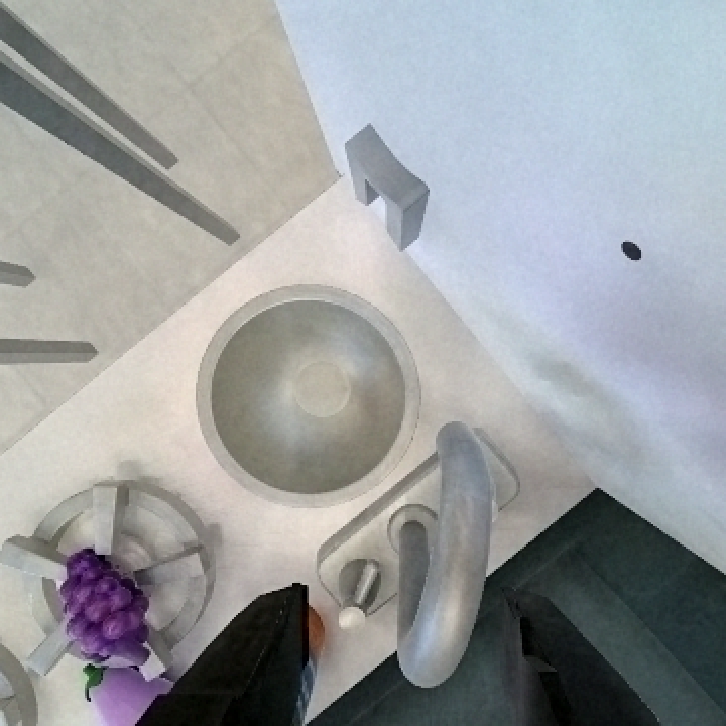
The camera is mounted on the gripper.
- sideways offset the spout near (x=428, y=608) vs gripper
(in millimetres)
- 8 mm to the right.
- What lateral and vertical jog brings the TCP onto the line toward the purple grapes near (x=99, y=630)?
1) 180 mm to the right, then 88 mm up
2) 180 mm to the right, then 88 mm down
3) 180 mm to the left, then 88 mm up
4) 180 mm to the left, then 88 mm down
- 4) 180 mm to the left, then 88 mm down
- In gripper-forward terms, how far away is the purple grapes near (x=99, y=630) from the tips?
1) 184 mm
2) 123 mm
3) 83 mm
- 2) 123 mm
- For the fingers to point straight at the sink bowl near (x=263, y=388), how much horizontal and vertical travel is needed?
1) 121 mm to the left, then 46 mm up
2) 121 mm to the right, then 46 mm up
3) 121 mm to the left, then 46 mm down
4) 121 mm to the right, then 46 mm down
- 1) 121 mm to the left, then 46 mm up
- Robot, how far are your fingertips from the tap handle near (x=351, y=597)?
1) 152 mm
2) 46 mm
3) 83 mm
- 1) 152 mm
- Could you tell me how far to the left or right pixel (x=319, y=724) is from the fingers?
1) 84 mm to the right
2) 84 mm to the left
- 2) 84 mm to the left
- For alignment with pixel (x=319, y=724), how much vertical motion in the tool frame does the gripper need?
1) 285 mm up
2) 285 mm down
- 2) 285 mm down
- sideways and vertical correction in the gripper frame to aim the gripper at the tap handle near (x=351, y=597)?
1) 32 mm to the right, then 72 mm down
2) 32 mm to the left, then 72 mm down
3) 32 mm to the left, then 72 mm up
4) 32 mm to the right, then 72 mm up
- 2) 32 mm to the left, then 72 mm down
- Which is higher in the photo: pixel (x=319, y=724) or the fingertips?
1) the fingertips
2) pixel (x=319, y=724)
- 1) the fingertips
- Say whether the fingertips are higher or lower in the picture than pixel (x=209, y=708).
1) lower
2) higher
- 2) higher
